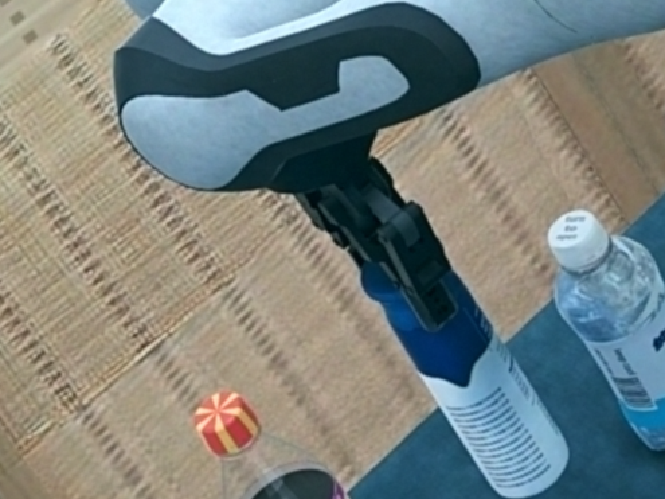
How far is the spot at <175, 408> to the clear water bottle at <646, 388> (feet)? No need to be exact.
3 ft

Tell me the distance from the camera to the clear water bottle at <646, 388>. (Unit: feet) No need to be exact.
10 ft

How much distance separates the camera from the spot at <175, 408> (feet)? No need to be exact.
13 ft

